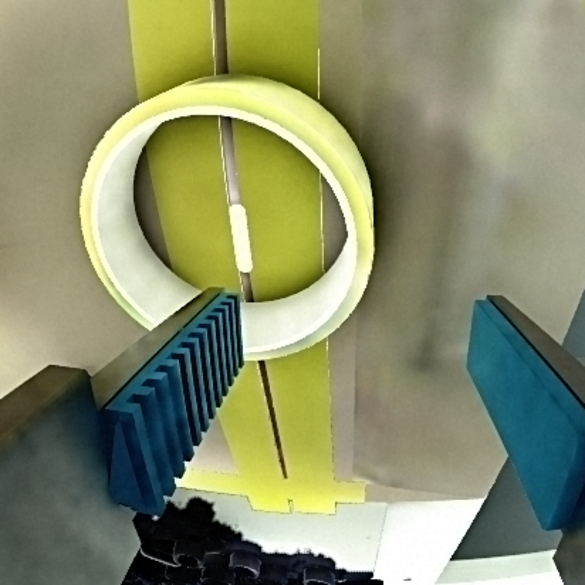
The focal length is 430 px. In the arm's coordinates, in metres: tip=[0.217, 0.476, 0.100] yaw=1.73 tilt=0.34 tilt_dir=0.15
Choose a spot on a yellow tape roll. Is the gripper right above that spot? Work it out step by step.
Yellow tape roll: pixel (256, 100)
Going straight down, the gripper lands at: (357, 254)
Gap right in the picture: about -0.024 m
Gap up in the picture: about 0.041 m
Picture right, in the arm's axes = (cos(yaw), sin(yaw)) = (cos(1.73), sin(1.73)) = (-0.159, 0.987)
Picture up, in the arm's axes = (-sin(yaw), cos(yaw)) = (-0.987, -0.159)
Move = gap right * picture right + gap up * picture up = -0.024 * (-0.159, 0.987) + 0.041 * (-0.987, -0.159) = (-0.037, -0.030) m
Goal = tip + move = (0.217, 0.476) + (-0.037, -0.030) = (0.180, 0.446) m
Distance to move = sqrt((-0.037)^2 + (-0.030)^2) = 0.048 m
Lined up (within 0.02 m)? 0.048 >= 0.02, so no
